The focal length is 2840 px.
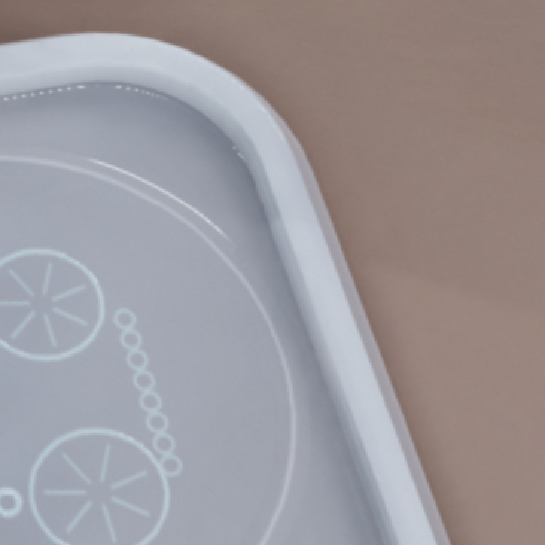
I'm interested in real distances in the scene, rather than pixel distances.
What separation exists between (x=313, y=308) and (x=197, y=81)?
4.5 centimetres

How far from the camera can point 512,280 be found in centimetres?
46.7

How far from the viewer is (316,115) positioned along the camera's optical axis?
0.477 m

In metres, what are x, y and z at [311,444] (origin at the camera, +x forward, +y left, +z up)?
(0.443, -0.006, -0.027)

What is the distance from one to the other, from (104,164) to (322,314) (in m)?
0.045

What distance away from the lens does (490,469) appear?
1.472ft

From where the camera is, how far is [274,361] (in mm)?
449

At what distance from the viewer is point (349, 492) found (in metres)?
0.440

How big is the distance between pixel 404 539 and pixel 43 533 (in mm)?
54

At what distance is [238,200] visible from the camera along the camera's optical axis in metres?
0.463

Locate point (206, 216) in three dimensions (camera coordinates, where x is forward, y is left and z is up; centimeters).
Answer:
(46.1, 1.1, 0.9)

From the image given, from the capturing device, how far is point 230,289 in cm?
45.4

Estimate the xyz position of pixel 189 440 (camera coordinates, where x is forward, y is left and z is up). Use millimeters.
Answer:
(440, 13, -26)

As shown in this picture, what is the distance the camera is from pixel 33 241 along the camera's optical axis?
1.485 ft

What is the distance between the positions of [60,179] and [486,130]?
0.075 metres

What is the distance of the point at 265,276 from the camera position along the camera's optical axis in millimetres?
457

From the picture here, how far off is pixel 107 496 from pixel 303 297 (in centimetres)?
4.7

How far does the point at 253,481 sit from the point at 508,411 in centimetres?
4.5
